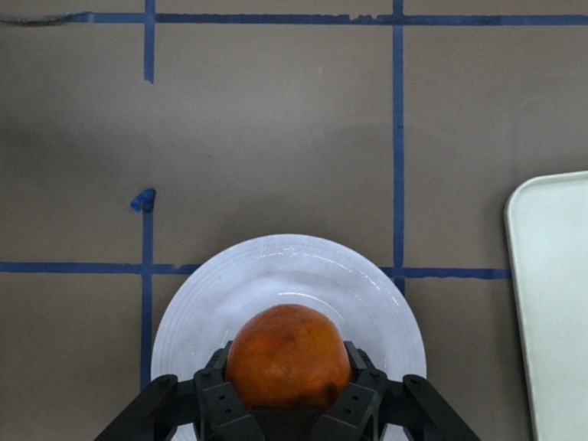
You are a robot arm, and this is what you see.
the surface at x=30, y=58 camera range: 25.5cm
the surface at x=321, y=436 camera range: 8.5cm
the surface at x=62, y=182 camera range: 25.3cm
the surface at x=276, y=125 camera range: 25.3cm
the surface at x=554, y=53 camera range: 25.2cm
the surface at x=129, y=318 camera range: 25.0cm
